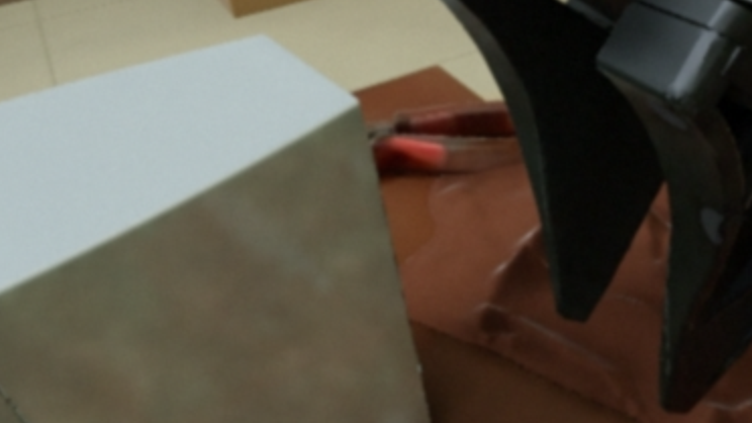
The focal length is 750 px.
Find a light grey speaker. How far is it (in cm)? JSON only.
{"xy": [160, 288], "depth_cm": 18.3}
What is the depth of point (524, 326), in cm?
33.8
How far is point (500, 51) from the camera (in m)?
0.176
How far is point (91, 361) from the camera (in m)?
0.178
